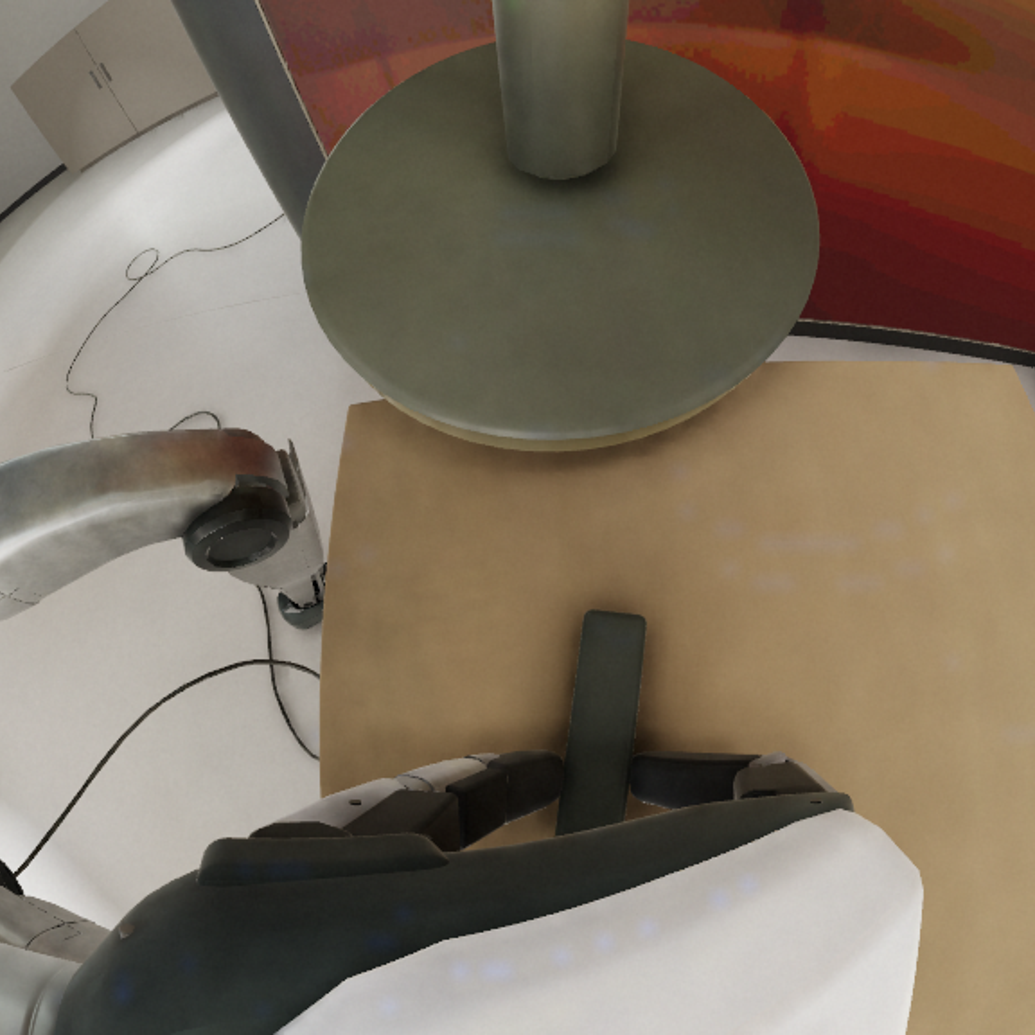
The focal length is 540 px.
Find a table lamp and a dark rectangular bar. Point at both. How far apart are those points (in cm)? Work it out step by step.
Table lamp: at (529, 306), depth ≈ 16.1 cm
Dark rectangular bar: at (611, 734), depth ≈ 14.8 cm
Difference across the image ≈ 13.3 cm
Depth difference = 16.1 - 14.8 = 1.3 cm
Straight-line distance = √(difference across the image² + depth difference²) = √(13.3² + 1.3²) = 13.4 cm
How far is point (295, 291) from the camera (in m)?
0.93
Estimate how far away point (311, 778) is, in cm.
58.8
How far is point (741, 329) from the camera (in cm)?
16.5
